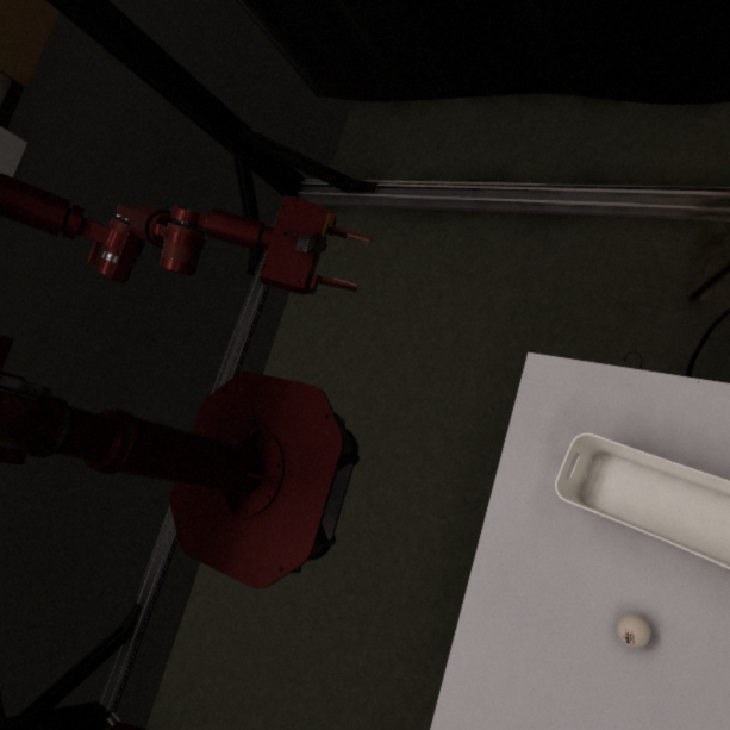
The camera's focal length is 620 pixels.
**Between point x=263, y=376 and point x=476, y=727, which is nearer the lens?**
Point x=476, y=727.

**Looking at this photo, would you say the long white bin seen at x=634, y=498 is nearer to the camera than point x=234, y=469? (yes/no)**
Yes.

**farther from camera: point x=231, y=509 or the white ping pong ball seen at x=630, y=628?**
Point x=231, y=509.

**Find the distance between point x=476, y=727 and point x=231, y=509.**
0.98 m.

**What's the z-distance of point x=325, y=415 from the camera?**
1.67 m.

